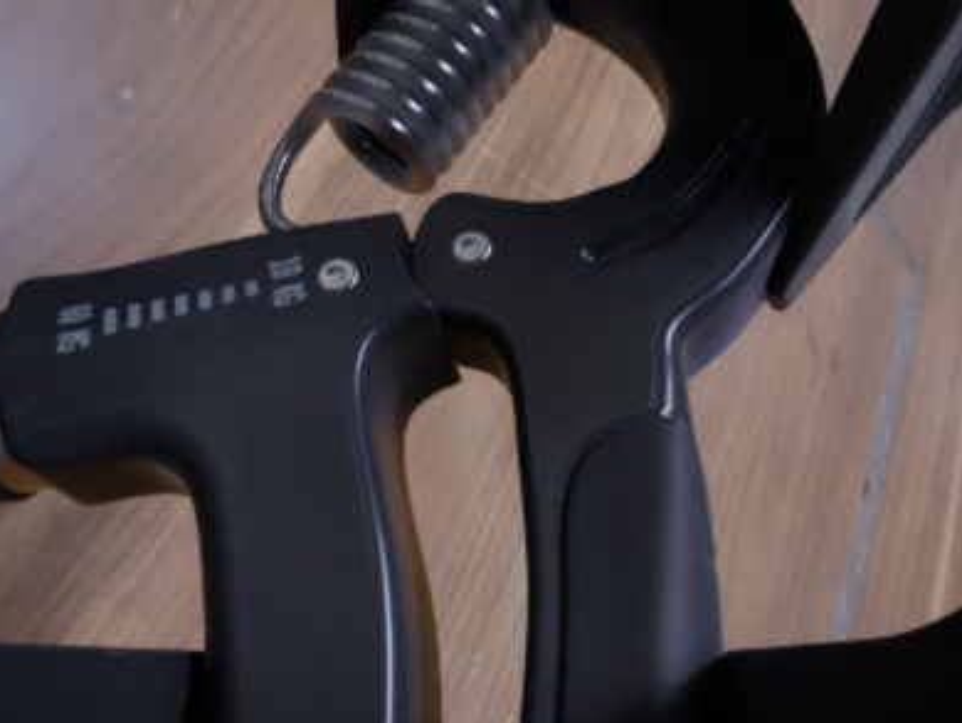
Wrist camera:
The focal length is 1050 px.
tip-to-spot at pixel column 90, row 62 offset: 4.5 inches to the left, then 1.2 inches up, then 8.0 inches forward
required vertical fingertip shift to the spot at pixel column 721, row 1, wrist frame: 2.5 inches up
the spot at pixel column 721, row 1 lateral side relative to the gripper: right
